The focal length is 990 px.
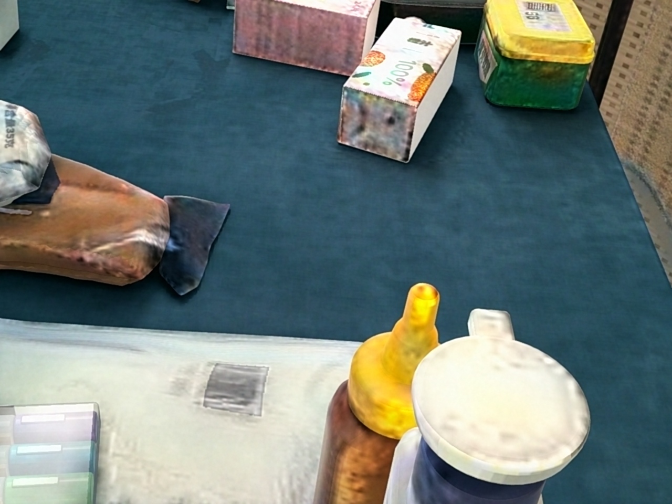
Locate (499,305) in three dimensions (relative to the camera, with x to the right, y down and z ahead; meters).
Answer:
(0.095, 0.031, 0.575)

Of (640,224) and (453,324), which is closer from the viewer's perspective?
(453,324)

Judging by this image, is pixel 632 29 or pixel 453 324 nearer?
pixel 453 324

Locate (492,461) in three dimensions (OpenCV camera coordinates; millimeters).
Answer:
(36, 48, 225)

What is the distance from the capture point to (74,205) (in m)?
0.558

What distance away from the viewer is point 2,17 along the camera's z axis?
0.726m

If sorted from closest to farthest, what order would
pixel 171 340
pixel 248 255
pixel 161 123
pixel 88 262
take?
pixel 171 340
pixel 88 262
pixel 248 255
pixel 161 123

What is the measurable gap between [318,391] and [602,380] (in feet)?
0.555

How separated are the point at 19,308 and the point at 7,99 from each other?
0.217 meters

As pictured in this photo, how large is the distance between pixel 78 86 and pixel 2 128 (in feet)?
0.554

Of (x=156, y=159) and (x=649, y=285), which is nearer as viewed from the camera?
(x=649, y=285)

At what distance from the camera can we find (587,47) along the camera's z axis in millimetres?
729

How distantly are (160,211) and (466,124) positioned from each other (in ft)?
0.865

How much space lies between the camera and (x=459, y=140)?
71.2cm

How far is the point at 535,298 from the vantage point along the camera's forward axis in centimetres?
58.3

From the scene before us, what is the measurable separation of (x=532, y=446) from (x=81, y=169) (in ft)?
1.368

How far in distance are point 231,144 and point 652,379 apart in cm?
31.4

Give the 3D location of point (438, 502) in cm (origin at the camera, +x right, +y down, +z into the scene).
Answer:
(2.6, 6.3, 25.0)

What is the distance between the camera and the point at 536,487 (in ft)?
0.808

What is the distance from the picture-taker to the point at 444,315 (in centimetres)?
56.2

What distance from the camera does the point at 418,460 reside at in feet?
0.841

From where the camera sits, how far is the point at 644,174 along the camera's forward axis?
1526 millimetres

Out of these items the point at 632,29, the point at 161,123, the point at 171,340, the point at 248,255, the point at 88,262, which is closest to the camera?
the point at 171,340
